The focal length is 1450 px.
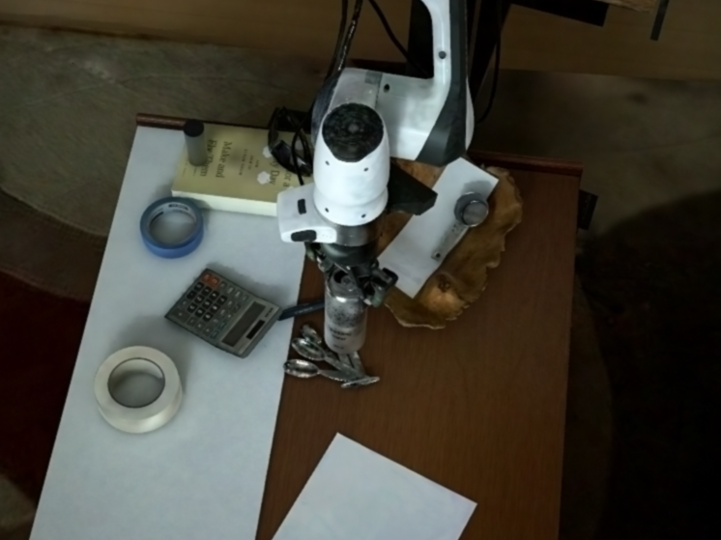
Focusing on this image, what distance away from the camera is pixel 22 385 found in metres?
2.484

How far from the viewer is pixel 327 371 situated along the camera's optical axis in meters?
2.048

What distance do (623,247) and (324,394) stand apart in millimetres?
842

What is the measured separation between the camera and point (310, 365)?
2056mm

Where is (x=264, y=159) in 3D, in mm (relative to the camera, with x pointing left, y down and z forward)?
(146, -167, 2211)

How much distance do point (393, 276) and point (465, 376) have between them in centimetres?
30.9

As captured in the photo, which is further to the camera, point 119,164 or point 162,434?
point 119,164

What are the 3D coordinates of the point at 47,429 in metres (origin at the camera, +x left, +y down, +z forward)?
(0.525, 0.268, 2.442)

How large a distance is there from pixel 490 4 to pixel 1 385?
1.172m

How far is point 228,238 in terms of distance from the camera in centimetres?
217.3

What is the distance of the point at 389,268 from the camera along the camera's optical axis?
6.944ft

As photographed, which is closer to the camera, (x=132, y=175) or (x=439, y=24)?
(x=439, y=24)

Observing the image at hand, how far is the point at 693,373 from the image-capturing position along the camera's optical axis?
2.522m

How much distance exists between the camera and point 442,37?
1638 millimetres

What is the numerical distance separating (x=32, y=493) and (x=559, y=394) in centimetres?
90.4

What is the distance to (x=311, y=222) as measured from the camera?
1.714 m

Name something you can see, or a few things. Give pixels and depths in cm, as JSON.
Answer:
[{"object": "silver can", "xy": [341, 334], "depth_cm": 194.3}, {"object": "cream masking tape roll", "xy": [125, 366], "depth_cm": 202.5}, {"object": "brown wooden bowl", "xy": [442, 297], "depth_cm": 207.8}]

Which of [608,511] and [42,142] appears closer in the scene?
[608,511]
